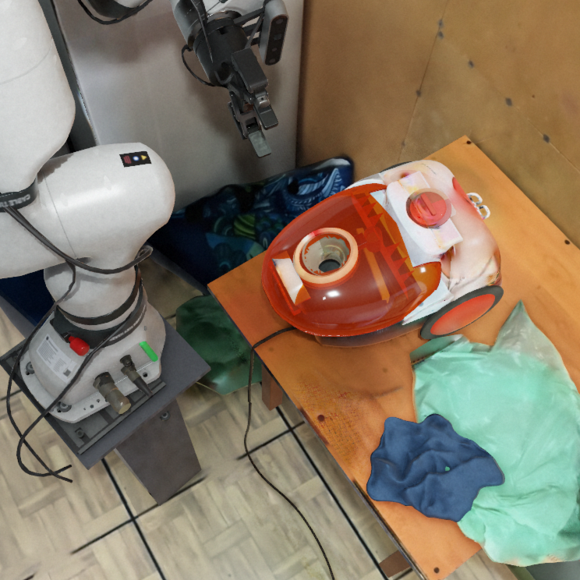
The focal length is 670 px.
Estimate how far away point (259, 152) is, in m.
0.99
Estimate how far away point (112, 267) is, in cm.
78.2
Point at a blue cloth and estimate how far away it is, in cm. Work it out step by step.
Location: (415, 457)
Endpoints: (377, 448), (496, 485)
Size in pixels = √((496 − 377)² + (485 − 448)²) = 125 px
Actual size ≈ 18.0 cm
Distance = focal length × actual size / size in pixels = 670 × 18.0 / 125 = 96.5 cm
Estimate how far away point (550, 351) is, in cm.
106.7
